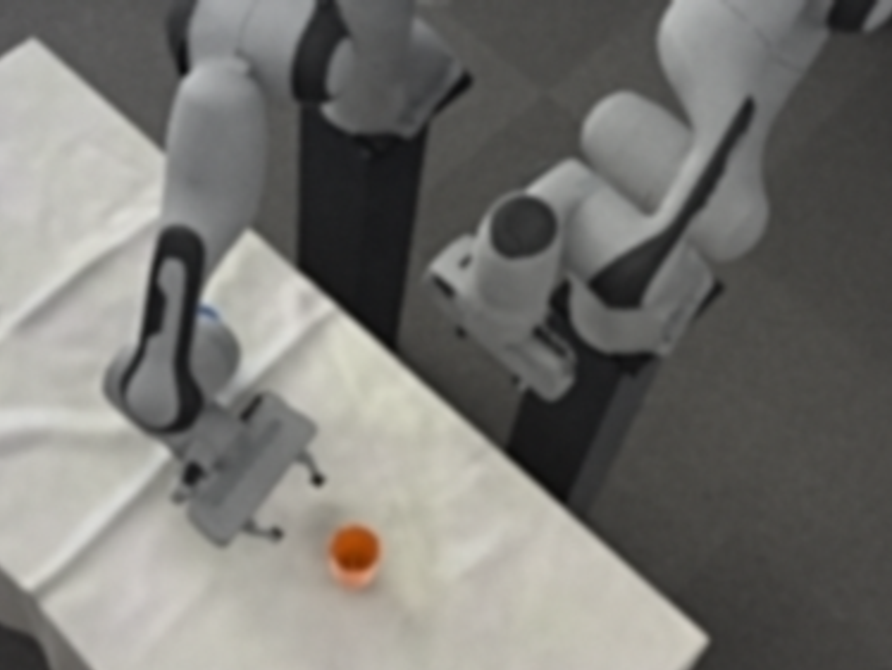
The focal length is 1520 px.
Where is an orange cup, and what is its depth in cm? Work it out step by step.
Position in the image: (356, 540)
Edge pixels: (343, 585), (362, 527)
Size in the image = √((362 - 343)² + (585 - 527)²) = 61 px
Real size ≈ 7.9 cm
Depth = focal length · real size / size in the image = 1520 · 7.9 / 61 = 196.9 cm
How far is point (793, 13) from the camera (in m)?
1.55
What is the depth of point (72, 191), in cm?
217.9
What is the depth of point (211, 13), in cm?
167.8
